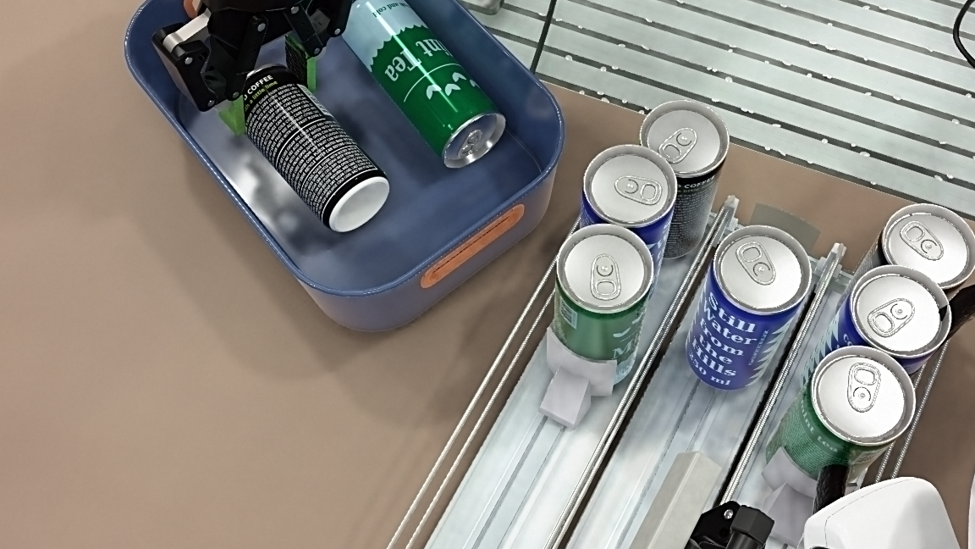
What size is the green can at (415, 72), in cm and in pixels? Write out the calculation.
Real size ≈ 14.0 cm
Edges: (355, 1), (485, 153)
Size in the image = sqrt((485 - 355)^2 + (153 - 1)^2) = 200 px
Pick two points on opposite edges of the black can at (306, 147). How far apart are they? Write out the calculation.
Real size ≈ 5.2 cm
Edges: (279, 173), (336, 120)
Size in the image = sqrt((336 - 279)^2 + (173 - 120)^2) = 78 px
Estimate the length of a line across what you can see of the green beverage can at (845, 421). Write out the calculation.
Real size ≈ 5.1 cm
Edges: (799, 391), (886, 448)
Size in the image = sqrt((886 - 799)^2 + (448 - 391)^2) = 104 px
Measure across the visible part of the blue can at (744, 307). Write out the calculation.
Real size ≈ 5.2 cm
Edges: (703, 286), (787, 329)
Size in the image = sqrt((787 - 703)^2 + (329 - 286)^2) = 94 px
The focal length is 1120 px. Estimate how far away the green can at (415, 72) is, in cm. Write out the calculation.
Depth = focal length * real size / size in the image = 1120 * 14.0 / 200 = 78.4 cm
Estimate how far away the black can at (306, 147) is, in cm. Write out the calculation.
Depth = focal length * real size / size in the image = 1120 * 5.2 / 78 = 74.7 cm
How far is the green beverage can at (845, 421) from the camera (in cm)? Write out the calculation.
Depth = focal length * real size / size in the image = 1120 * 5.1 / 104 = 54.9 cm
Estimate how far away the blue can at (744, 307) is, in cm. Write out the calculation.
Depth = focal length * real size / size in the image = 1120 * 5.2 / 94 = 62.0 cm
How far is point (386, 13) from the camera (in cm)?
77.9
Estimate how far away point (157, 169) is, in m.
0.799
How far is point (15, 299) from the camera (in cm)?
75.5
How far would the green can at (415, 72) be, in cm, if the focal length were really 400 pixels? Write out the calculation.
Depth = focal length * real size / size in the image = 400 * 14.0 / 200 = 28.0 cm
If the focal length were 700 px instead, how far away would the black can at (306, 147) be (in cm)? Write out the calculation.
Depth = focal length * real size / size in the image = 700 * 5.2 / 78 = 46.7 cm
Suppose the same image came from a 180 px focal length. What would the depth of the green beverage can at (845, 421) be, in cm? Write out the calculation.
Depth = focal length * real size / size in the image = 180 * 5.1 / 104 = 8.8 cm
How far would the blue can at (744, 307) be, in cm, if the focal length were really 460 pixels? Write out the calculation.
Depth = focal length * real size / size in the image = 460 * 5.2 / 94 = 25.4 cm
